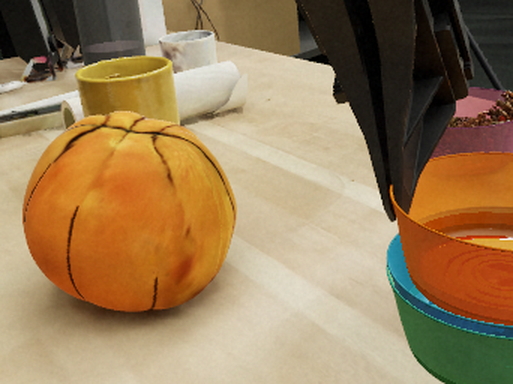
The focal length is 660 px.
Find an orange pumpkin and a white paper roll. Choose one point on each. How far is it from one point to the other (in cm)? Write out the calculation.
Orange pumpkin: pixel (90, 203), depth ~ 36.9 cm
White paper roll: pixel (207, 93), depth ~ 75.8 cm
Offset across the image ~ 13.5 cm
Depth offset = 75.8 - 36.9 = 38.9 cm
Straight-line distance = sqrt(offset across the image**2 + depth offset**2) = sqrt(13.5**2 + 38.9**2) = 41.2 cm
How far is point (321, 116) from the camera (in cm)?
74.4
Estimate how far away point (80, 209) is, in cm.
37.0
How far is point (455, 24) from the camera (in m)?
0.350
